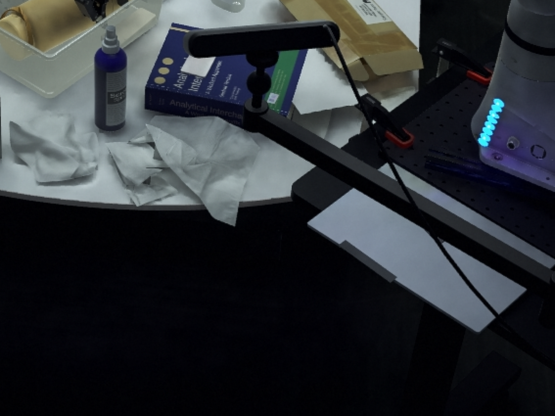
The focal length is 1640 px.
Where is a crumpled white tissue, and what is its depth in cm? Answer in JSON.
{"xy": [210, 159], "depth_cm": 260.2}
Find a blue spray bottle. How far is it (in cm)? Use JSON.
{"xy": [110, 96], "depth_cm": 259.4}
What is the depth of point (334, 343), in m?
3.287
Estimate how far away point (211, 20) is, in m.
2.878
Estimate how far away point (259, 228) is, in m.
3.467
